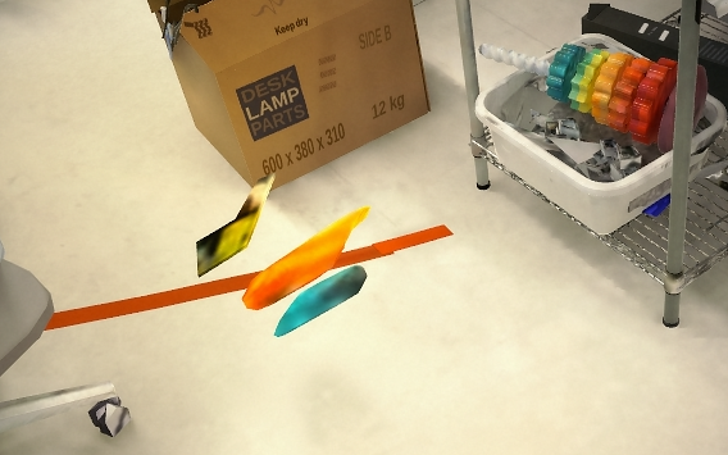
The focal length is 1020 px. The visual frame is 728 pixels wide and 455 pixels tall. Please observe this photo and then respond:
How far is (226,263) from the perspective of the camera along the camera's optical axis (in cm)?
204.3

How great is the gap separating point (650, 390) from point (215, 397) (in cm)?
74.2

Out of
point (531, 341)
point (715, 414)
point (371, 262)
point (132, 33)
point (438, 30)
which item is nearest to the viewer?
point (715, 414)

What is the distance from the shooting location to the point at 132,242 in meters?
2.136

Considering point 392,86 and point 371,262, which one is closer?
point 371,262

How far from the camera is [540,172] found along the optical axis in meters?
1.777

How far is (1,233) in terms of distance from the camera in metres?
2.231

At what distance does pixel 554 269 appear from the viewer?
1882mm

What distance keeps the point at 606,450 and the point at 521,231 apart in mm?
515

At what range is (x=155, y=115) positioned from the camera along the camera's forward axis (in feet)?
8.066

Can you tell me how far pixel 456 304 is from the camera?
186.1 centimetres

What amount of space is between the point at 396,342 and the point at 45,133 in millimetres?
1150

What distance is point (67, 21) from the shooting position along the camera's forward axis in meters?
2.869

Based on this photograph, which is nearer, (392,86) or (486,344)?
(486,344)

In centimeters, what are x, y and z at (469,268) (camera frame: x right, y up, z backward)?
(19.9, -7.7, -192.0)

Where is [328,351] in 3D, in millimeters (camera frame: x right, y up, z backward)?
(-63, -223, -1830)

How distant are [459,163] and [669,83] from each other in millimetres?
567
